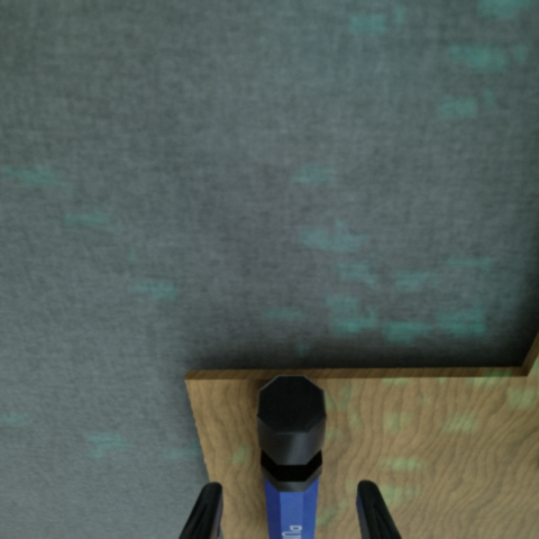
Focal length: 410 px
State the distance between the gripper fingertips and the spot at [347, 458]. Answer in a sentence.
The Euclidean distance from the gripper fingertips to the spot at [347, 458] is 80 mm.

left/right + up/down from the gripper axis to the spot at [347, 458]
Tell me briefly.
Shift 26 mm right and 48 mm down.

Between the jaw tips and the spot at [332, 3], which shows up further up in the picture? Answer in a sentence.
In the picture, the spot at [332, 3] appears further up.

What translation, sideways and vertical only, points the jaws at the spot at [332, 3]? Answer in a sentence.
Aiming the tool tip at the spot at [332, 3] without moving forward requires 12 mm right and 129 mm up.

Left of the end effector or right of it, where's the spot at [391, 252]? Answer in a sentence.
Aligning the TCP with the spot at [391, 252] requires a shift to the right.

